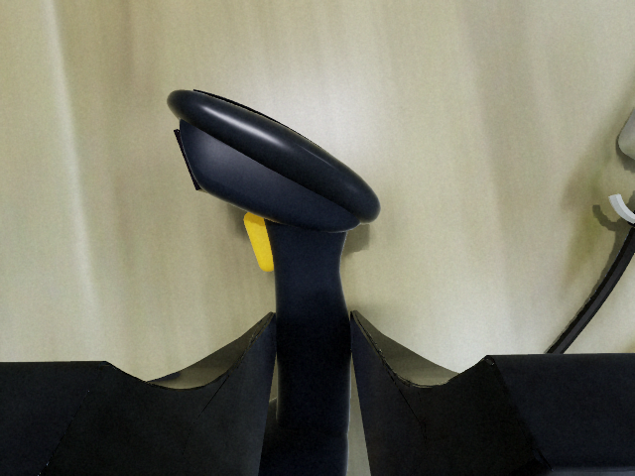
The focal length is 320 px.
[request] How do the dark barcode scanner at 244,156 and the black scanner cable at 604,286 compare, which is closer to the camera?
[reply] dark barcode scanner
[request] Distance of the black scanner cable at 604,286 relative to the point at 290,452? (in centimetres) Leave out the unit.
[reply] 17.7
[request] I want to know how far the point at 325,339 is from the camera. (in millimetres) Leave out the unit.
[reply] 131
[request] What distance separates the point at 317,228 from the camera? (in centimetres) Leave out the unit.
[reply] 12.3
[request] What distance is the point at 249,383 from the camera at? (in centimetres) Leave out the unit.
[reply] 9.7
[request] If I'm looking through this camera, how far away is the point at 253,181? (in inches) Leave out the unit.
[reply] 4.5
